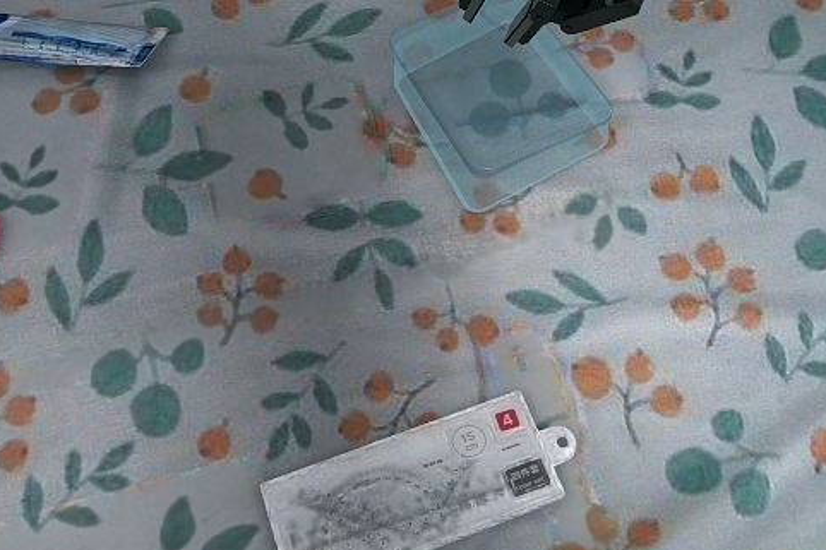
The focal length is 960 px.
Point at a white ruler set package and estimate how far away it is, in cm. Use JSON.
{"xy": [418, 473], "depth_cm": 60.8}
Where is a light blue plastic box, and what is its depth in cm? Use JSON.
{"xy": [506, 184], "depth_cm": 68.0}
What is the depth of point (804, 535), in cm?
61.0
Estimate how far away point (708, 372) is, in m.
0.65
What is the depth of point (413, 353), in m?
0.65
